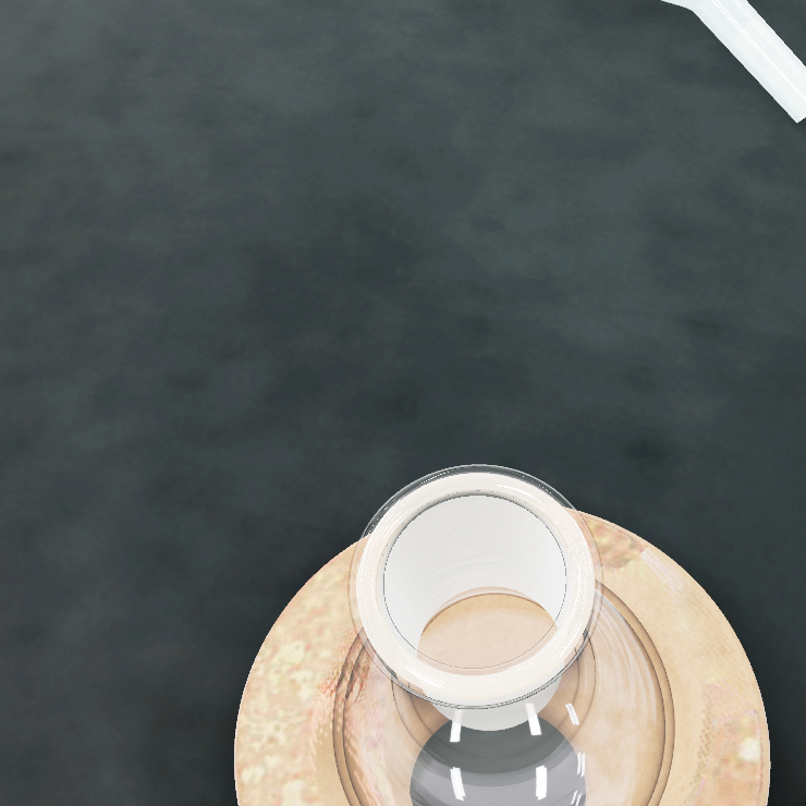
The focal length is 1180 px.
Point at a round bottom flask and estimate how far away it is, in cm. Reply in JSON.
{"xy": [516, 725], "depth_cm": 13.2}
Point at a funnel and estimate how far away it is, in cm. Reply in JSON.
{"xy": [746, 39], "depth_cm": 29.2}
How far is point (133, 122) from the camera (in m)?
0.297
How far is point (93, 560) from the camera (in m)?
0.224
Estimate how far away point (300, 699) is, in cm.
17.6
